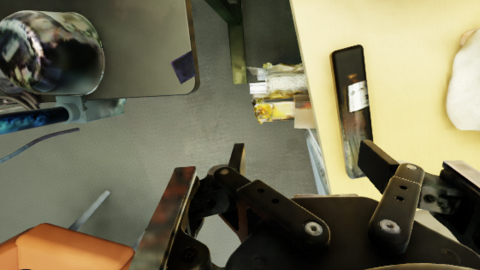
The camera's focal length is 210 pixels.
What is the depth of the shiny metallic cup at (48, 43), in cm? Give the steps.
Physical span ~ 8.1 cm
Edge pixels: (47, 94), (49, 12)
Apparent span = sqrt((49 - 47)**2 + (94 - 12)**2) = 82 px
Distance = focal length * physical span / apparent span = 210 * 8.1 / 82 = 20.7 cm
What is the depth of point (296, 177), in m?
1.16
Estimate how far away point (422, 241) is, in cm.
7.3
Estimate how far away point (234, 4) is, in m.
0.87
